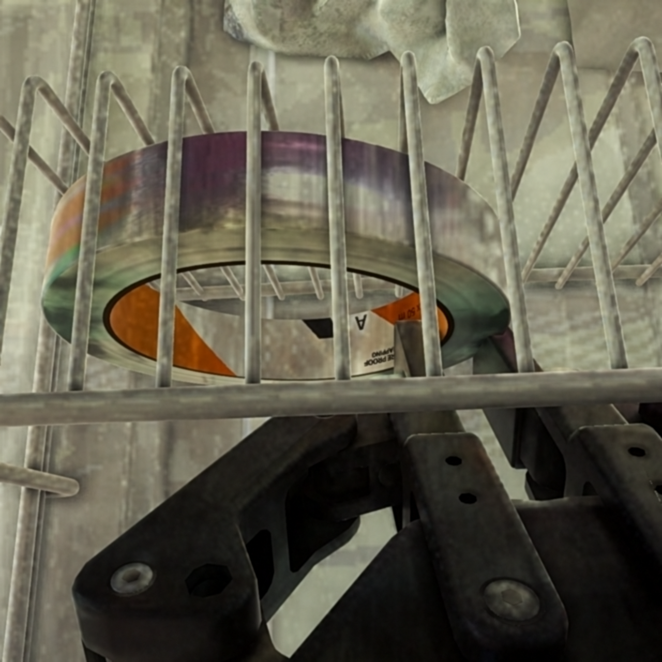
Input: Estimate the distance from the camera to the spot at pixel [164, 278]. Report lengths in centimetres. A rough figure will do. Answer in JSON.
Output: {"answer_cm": 10}
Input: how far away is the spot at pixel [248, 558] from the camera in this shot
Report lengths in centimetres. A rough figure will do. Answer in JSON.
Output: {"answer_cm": 9}
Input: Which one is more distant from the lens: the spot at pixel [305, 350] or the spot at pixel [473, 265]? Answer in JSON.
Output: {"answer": "spot at pixel [305, 350]"}
